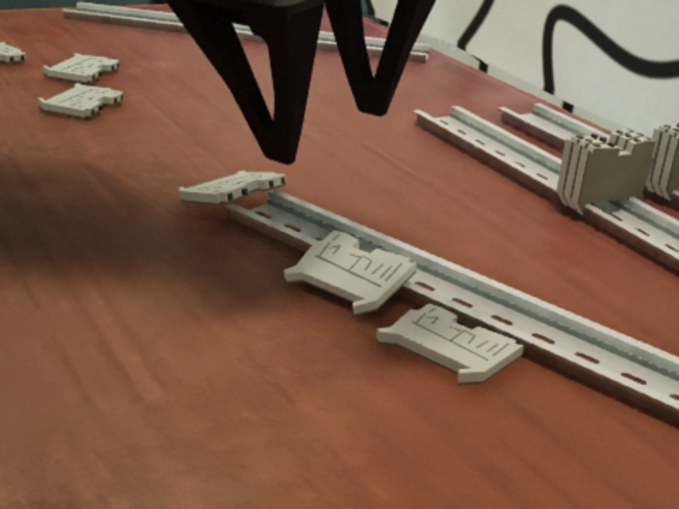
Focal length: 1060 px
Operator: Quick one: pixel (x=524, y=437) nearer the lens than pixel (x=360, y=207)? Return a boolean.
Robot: True
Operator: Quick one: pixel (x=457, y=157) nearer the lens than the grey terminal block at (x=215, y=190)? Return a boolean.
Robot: False
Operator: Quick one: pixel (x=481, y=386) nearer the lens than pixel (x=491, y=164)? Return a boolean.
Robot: True
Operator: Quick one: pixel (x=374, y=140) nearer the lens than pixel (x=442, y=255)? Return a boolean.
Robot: False
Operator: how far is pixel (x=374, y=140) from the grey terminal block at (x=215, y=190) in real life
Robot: Measured point to point, the grey terminal block at (x=215, y=190) and pixel (x=374, y=140) are 6.1 in apart.
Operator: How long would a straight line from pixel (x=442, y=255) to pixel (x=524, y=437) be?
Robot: The real-world distance between pixel (x=442, y=255) and pixel (x=524, y=437) is approximately 5.7 in.
